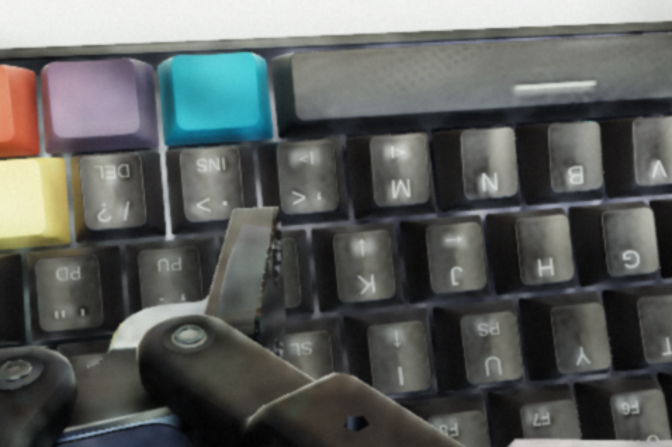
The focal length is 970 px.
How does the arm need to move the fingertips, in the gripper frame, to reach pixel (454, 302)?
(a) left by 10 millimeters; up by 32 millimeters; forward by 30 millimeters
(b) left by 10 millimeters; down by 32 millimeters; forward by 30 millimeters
b
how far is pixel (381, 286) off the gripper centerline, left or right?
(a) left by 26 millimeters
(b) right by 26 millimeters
a
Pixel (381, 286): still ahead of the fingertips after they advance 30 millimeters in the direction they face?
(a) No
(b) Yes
a
